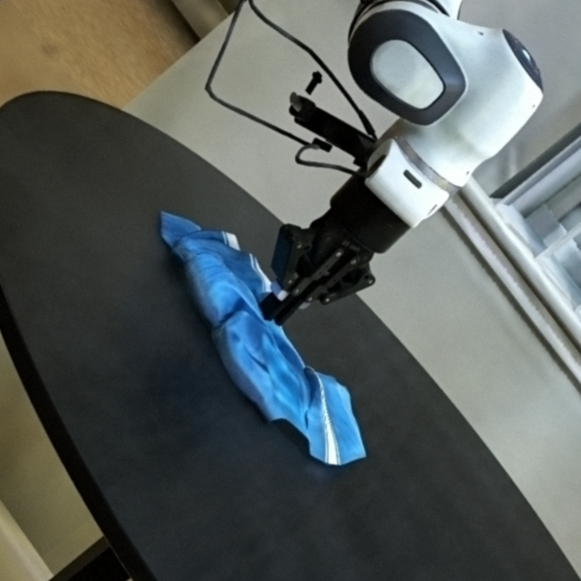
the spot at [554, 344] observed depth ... 3.06 m
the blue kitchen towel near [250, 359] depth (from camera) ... 2.26 m
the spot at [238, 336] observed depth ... 2.27 m
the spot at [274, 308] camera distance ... 2.34 m
